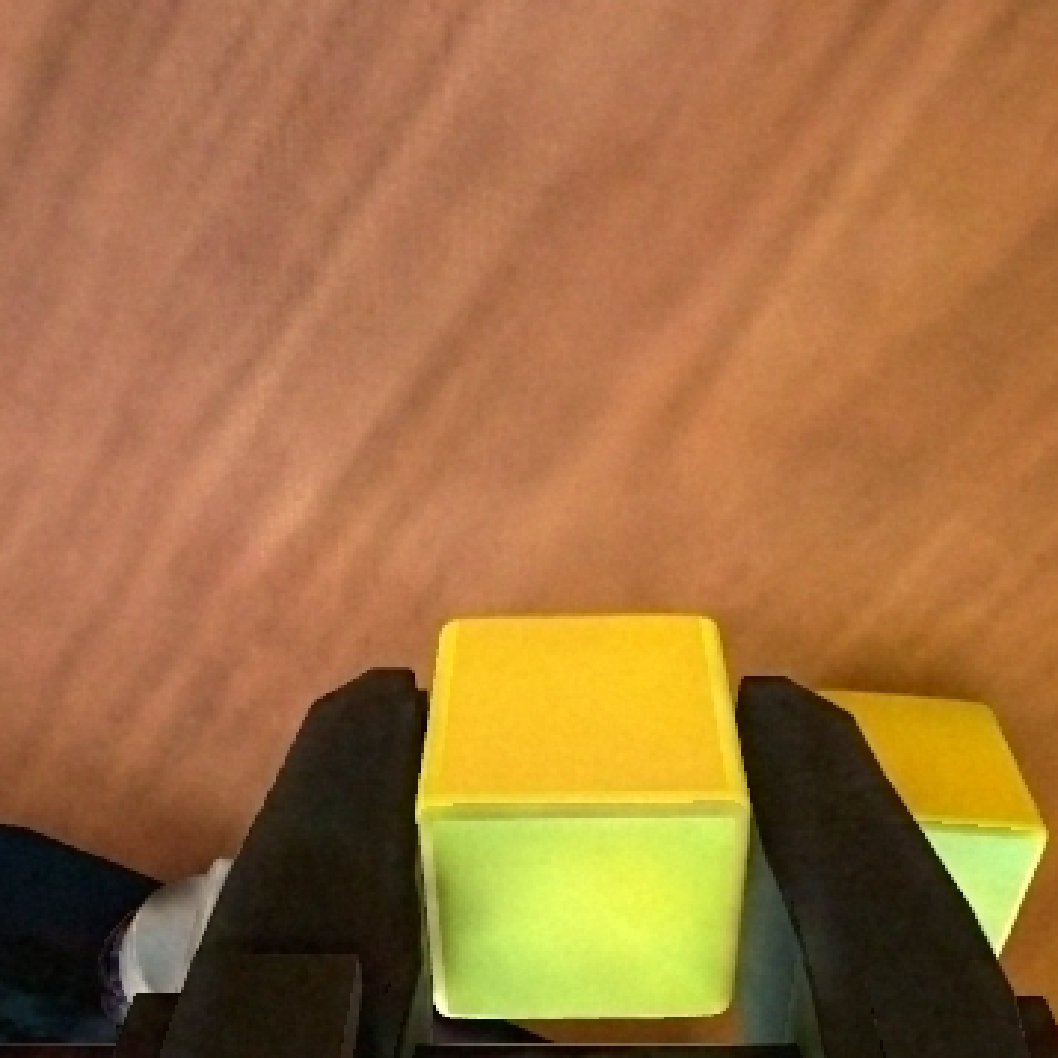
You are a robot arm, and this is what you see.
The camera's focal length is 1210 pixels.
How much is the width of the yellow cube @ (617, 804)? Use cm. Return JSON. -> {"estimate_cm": 2.9}
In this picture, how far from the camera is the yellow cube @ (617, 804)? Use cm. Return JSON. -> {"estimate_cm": 10.5}
